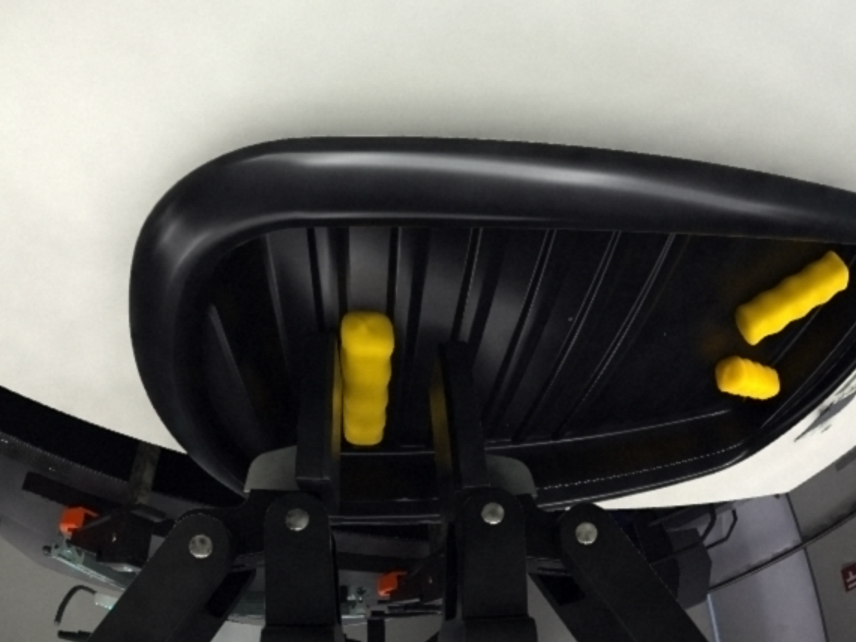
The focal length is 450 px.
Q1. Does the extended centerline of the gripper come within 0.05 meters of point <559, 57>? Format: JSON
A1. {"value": false}

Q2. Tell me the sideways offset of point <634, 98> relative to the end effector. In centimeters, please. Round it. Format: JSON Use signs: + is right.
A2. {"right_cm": 5}

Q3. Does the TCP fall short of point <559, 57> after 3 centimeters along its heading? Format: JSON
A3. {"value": false}

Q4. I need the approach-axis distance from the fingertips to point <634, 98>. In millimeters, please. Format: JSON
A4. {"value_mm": 11}

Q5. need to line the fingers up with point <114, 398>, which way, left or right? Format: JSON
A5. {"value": "left"}

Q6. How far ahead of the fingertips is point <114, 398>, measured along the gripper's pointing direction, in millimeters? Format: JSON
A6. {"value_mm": 10}

